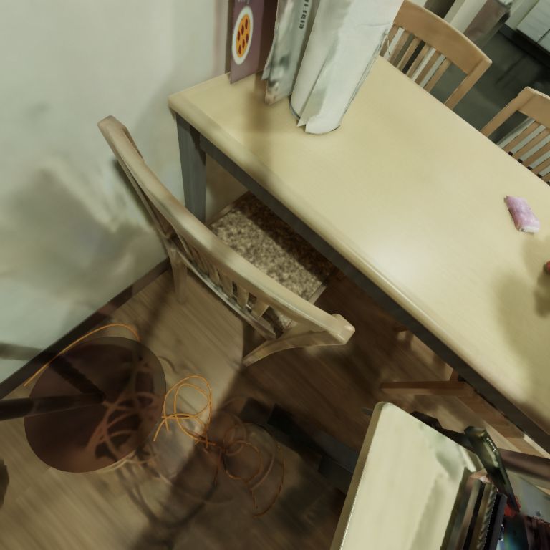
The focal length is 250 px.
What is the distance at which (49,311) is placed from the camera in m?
0.754

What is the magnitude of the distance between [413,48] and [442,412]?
1.576 meters

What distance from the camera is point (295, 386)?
1.126 meters

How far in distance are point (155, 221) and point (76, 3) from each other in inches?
14.07

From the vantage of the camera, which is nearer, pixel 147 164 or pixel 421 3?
pixel 147 164

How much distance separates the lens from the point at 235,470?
3.131ft

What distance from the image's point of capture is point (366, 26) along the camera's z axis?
449 millimetres

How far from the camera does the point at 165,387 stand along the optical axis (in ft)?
3.253

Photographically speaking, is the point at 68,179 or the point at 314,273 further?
the point at 314,273

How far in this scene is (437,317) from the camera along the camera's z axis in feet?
1.640

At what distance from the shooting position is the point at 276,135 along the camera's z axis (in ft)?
1.931

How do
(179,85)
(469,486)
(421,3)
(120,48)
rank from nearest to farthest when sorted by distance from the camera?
(469,486) → (120,48) → (179,85) → (421,3)

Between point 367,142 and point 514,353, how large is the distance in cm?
58.0

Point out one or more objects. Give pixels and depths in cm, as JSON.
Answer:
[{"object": "wooden chair", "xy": [278, 274], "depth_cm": 81.5}, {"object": "purple packet", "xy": [526, 218], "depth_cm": 67.9}]

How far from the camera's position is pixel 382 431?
1.184ft

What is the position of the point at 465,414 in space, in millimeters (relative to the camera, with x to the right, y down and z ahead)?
(961, 701, 1279)

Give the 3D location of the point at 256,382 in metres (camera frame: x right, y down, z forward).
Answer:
(-0.082, 0.463, 1.092)

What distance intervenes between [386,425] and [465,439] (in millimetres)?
126
